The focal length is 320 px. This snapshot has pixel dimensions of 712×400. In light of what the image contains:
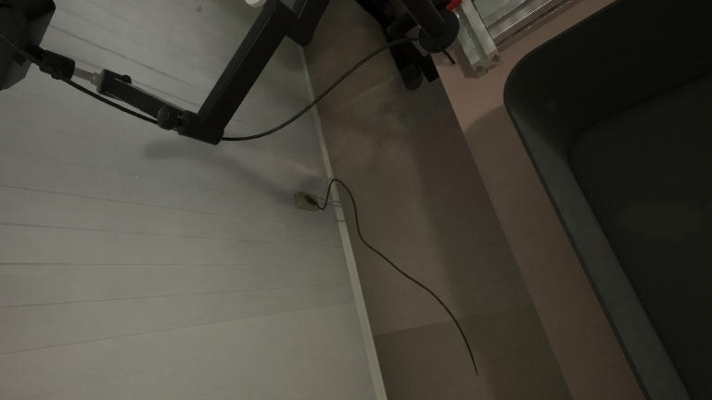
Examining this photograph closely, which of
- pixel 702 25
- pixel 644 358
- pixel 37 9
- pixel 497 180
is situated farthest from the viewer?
pixel 497 180

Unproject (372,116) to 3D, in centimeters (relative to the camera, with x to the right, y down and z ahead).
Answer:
(7.7, -39.7, 152.1)

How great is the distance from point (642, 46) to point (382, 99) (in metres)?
1.263

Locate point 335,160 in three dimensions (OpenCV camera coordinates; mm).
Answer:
(-106, -200, 1626)

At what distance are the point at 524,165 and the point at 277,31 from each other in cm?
34.1

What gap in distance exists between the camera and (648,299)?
1.072 ft

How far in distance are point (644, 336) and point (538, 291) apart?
12.2 centimetres

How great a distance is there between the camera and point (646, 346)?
25.8 cm

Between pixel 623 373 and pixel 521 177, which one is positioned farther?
pixel 521 177

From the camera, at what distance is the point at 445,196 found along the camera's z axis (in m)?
1.235

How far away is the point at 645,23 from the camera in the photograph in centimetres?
26.7

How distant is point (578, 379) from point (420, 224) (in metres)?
0.935

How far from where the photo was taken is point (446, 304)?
117.0 centimetres

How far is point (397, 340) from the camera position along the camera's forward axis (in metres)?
1.267

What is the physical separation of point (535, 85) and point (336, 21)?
1746 mm

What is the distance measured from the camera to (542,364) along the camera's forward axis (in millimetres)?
965

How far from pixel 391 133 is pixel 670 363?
122.7 cm

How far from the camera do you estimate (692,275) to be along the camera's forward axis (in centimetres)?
31.1

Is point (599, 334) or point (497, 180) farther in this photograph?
point (497, 180)

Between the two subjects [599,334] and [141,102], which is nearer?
[599,334]

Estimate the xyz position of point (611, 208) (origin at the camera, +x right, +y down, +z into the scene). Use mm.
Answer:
(284, 10, 357)

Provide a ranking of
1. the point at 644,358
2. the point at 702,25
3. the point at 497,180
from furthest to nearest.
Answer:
the point at 497,180
the point at 702,25
the point at 644,358

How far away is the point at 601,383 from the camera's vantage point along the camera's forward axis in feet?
1.118
